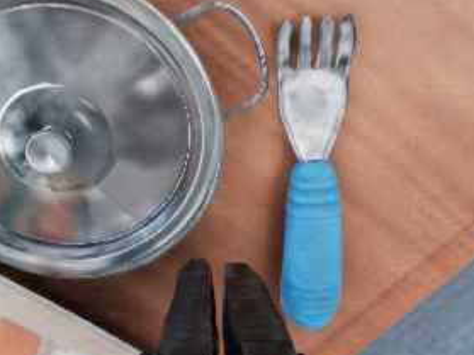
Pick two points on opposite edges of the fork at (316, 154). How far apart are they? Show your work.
Physical size ~ 11.2 cm
Edge pixels: (316, 50), (316, 327)
Size in pixels = 327 - 50 = 277 px
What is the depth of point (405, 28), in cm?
15.1
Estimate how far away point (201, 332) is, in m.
0.12
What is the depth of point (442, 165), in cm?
17.0
